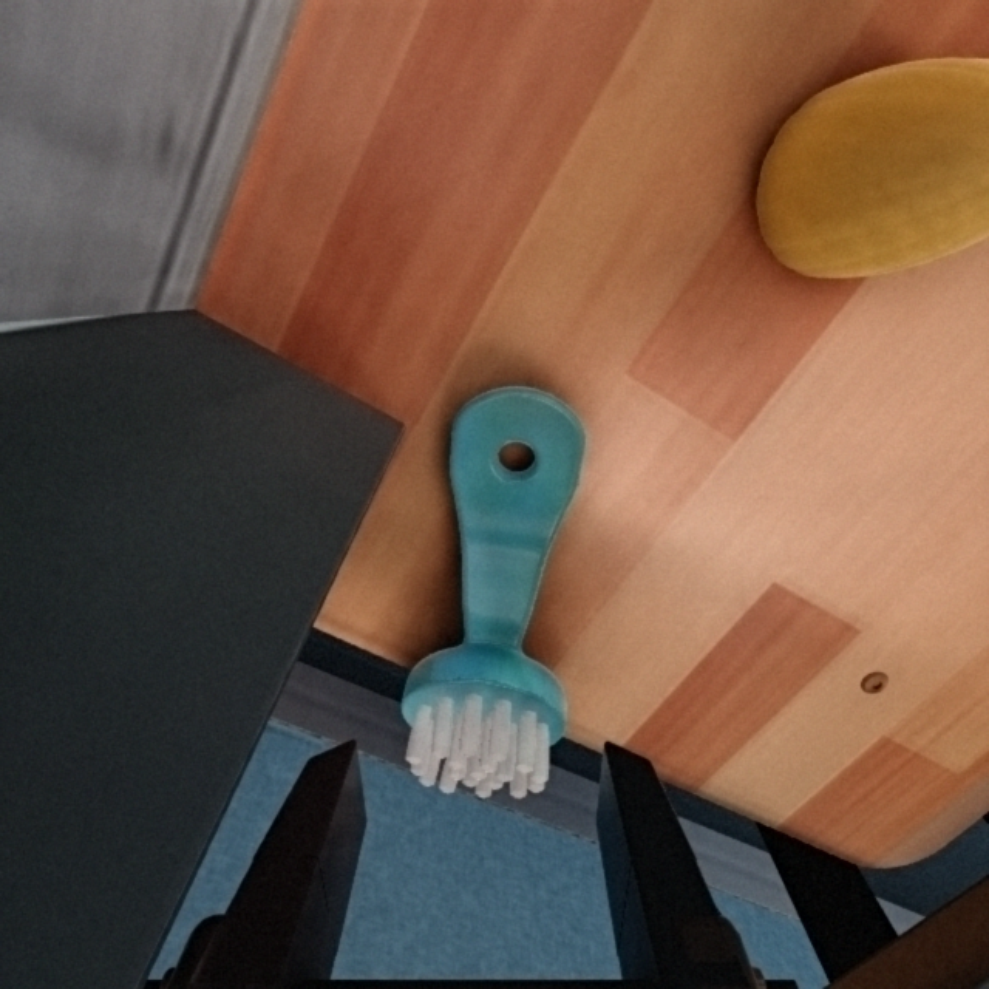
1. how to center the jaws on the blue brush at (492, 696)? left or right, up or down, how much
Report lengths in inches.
0.2 right, 0.6 up
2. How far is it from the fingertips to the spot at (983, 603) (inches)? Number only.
5.3
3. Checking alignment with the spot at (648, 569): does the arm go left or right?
right
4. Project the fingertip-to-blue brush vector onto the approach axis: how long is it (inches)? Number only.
0.3
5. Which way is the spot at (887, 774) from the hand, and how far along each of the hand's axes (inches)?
4.8 right, 1.4 down, 1.2 forward
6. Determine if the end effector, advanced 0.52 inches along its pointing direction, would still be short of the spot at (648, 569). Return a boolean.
true
